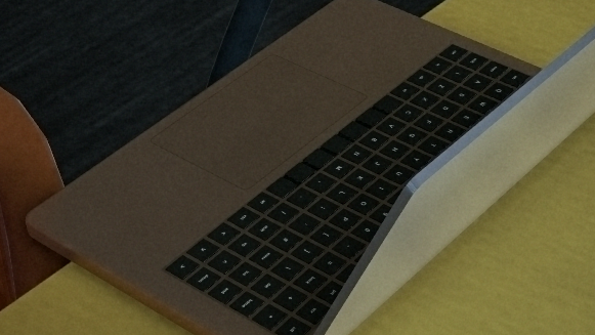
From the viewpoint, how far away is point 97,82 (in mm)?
2363

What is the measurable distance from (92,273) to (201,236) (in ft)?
0.226

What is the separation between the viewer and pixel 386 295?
32.80 inches

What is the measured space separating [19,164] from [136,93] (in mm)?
1399

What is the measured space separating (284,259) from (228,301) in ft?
0.150

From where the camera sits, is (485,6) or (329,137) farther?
(485,6)

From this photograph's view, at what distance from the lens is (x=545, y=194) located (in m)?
0.926

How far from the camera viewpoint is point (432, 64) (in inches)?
40.17

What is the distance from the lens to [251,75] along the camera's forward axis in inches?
40.41

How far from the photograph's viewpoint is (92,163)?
220.1 centimetres

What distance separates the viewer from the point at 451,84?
39.37 inches

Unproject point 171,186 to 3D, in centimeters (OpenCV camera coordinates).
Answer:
(-8.0, 1.2, 93.7)

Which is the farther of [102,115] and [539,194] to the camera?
[102,115]

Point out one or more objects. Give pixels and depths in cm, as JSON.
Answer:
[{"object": "laptop", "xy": [375, 110], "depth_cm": 98.3}]

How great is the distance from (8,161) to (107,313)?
5.25 inches

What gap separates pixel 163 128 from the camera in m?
0.985

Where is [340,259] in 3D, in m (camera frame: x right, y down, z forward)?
(0.026, 0.055, 0.871)

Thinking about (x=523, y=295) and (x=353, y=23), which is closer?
(x=523, y=295)
